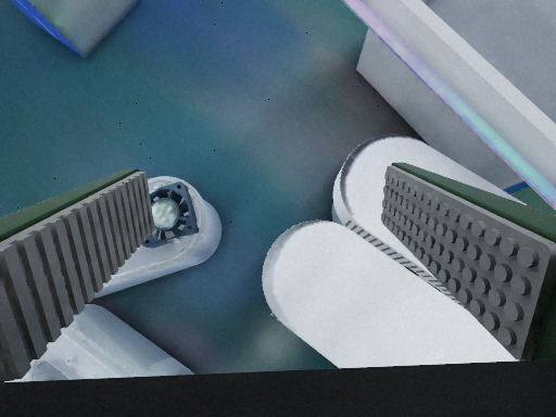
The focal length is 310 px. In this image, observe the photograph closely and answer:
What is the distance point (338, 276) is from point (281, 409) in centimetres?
17.1

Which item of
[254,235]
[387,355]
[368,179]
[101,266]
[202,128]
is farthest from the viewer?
[202,128]

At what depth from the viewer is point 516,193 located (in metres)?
0.278

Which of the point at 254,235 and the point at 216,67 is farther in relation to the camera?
the point at 216,67

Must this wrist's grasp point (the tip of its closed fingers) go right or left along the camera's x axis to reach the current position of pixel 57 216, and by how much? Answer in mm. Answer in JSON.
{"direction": "left", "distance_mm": 41}

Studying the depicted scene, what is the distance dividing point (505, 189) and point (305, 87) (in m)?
0.197

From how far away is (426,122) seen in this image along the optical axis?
0.895ft

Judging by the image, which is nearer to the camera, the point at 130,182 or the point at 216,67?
the point at 130,182

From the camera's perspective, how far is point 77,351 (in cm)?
21.2

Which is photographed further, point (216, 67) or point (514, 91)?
point (216, 67)

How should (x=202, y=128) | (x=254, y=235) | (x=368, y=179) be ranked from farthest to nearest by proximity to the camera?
(x=202, y=128) → (x=254, y=235) → (x=368, y=179)

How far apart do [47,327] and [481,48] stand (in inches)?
13.91

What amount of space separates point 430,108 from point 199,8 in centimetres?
26.3

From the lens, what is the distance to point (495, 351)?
0.174 meters

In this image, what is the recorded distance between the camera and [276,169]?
295 mm

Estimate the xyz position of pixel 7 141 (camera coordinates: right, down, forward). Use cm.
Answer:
(-27.6, -6.8, 31.6)

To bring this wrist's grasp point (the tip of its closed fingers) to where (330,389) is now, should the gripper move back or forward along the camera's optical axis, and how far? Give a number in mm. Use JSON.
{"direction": "back", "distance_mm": 100}

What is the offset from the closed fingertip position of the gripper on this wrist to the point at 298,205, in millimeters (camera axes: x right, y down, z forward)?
(23, 5, 163)

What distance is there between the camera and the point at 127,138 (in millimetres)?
310

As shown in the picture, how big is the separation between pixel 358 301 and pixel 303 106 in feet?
0.654

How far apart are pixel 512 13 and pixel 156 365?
0.385 metres

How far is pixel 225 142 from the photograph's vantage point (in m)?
0.303

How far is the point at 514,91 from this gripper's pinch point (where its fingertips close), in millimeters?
165

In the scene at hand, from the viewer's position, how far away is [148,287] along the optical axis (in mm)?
279

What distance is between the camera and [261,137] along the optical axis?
30.2cm

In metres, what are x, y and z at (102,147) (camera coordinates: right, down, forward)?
(-0.175, -0.061, 0.309)

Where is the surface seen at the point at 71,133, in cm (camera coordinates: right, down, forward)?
(-21.0, -7.6, 31.4)
